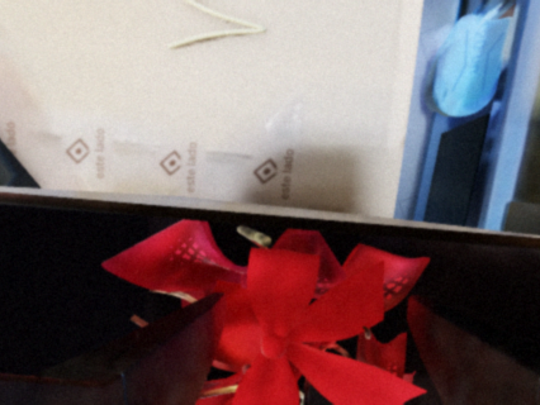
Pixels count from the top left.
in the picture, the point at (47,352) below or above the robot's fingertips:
Below
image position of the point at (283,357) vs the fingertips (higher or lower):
Lower
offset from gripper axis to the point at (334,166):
1.3 cm to the right / 5.0 cm up
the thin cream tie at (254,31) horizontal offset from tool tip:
3.1 cm to the left
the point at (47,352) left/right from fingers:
11.6 cm to the left
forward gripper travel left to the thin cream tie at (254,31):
6.9 cm
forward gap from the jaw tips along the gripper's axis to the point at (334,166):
6.9 cm
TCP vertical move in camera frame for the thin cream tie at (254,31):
Up
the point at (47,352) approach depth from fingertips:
1.7 cm
